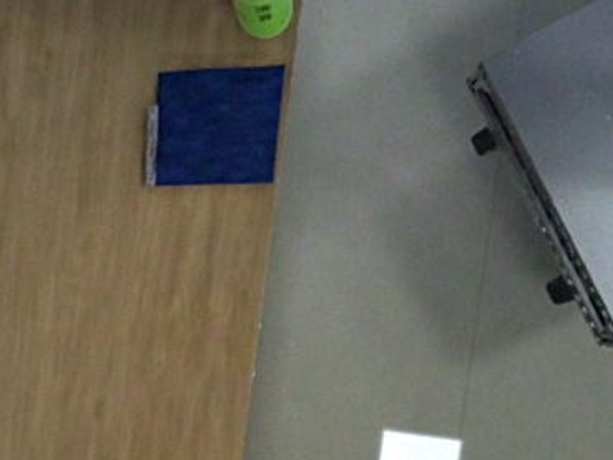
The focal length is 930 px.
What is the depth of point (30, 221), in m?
1.277
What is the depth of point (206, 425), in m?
1.271
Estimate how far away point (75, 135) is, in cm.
126.6
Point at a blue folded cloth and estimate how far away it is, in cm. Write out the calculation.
Pixel: (186, 132)
Edge pixels: (147, 125), (279, 125)
Size in the image = 279 - 147 = 132 px
True size ~ 17.4 cm
Distance from the camera = focal length * true size / size in the image = 930 * 17.4 / 132 = 122.6 cm
